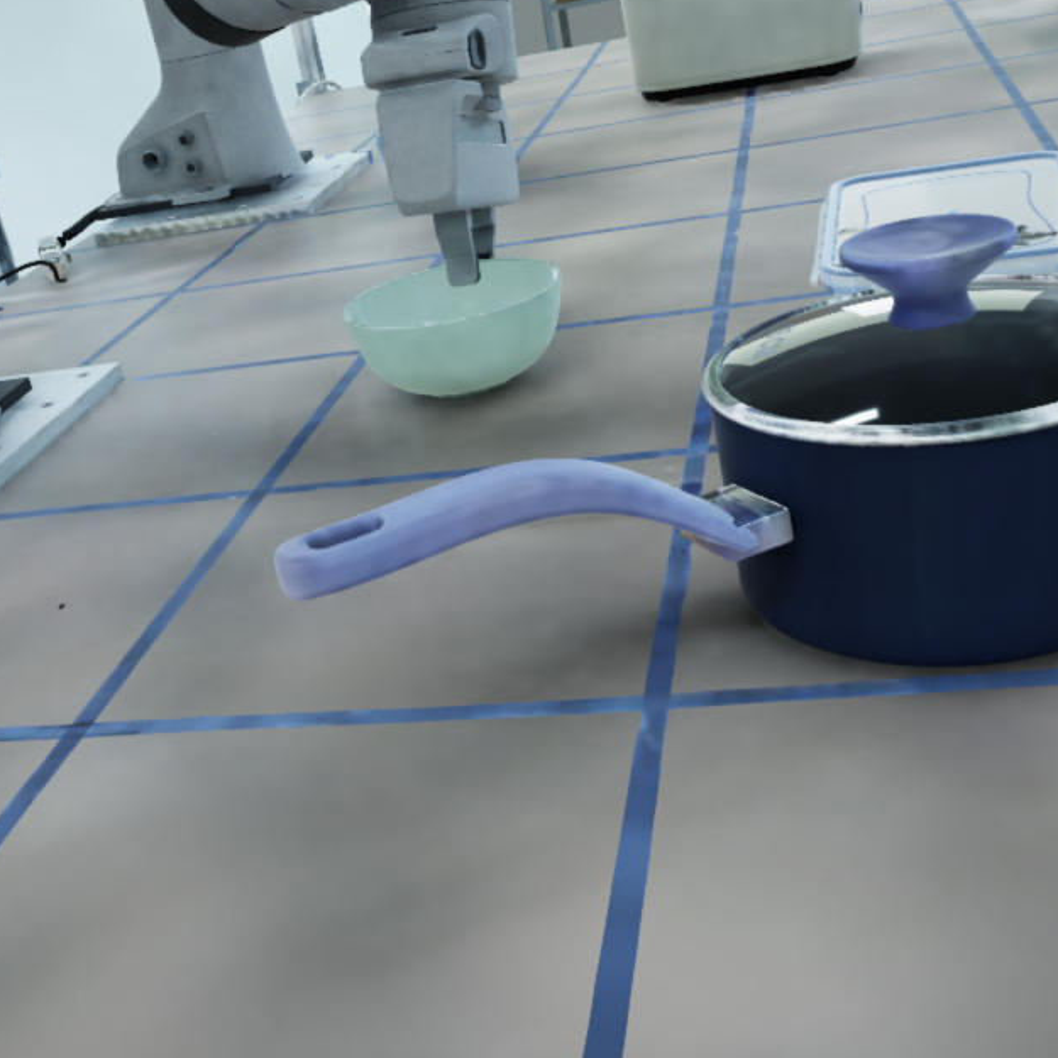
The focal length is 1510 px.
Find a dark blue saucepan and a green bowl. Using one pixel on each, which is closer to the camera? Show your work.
Dark blue saucepan: pixel (901, 557), depth ≈ 51.5 cm
Green bowl: pixel (495, 312), depth ≈ 85.4 cm
Comparison: 51.5 < 85.4
Closer: dark blue saucepan
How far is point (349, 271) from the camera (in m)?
1.269
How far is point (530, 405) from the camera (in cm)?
87.3
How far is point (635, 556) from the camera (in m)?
0.666
